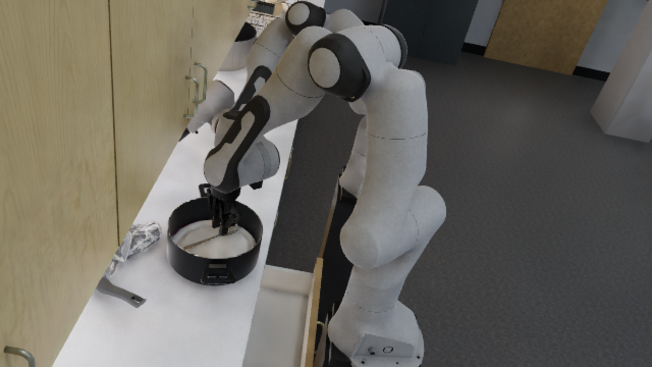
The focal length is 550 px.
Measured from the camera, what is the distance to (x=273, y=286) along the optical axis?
5.348 ft

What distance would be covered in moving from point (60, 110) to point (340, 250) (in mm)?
1260

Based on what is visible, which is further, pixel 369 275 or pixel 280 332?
pixel 280 332

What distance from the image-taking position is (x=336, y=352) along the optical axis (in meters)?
1.210

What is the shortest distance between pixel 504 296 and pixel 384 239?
2091 mm

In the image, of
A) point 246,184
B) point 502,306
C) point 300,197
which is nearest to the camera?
point 246,184

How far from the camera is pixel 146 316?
4.210 feet

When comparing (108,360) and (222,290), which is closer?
(108,360)

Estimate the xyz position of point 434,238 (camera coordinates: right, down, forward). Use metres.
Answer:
(0.614, 0.308, 3.122)

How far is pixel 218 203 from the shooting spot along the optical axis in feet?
4.637

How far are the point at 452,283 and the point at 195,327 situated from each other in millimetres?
1841

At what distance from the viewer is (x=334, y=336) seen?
122.6 cm

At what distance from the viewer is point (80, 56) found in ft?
2.248

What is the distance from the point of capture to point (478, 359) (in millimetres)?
2477

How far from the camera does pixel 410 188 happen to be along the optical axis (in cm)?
98.7

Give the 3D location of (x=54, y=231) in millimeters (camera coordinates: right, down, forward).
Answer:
(-348, 62, 707)

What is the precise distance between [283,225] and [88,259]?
2.120 m
